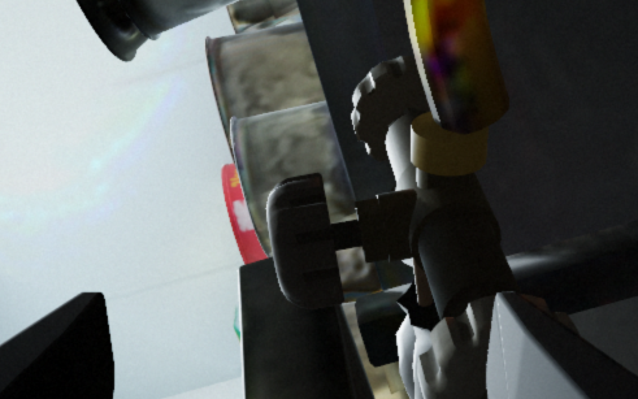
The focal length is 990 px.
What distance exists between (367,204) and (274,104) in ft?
2.684

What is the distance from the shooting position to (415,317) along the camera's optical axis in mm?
219

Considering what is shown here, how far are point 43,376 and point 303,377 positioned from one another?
0.312m

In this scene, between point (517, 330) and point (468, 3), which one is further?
point (468, 3)

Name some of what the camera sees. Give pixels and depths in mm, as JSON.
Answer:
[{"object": "gas hose", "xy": [439, 12], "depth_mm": 190}]

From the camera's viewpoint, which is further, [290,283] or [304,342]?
[304,342]

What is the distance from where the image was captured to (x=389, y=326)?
47.5 cm

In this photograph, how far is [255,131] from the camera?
2.888ft

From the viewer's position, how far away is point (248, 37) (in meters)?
1.066

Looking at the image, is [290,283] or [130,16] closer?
[290,283]

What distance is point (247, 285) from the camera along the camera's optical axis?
48.3 centimetres

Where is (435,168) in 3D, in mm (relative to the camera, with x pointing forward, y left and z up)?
(202, -24, 6)

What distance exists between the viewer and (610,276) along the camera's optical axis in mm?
470

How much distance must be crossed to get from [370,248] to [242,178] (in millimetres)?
657

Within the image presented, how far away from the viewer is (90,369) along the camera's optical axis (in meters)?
0.114

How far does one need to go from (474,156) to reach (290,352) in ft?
0.772

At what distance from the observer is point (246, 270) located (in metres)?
0.497

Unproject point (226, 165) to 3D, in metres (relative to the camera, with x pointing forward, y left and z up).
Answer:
(1.301, 0.122, 0.045)
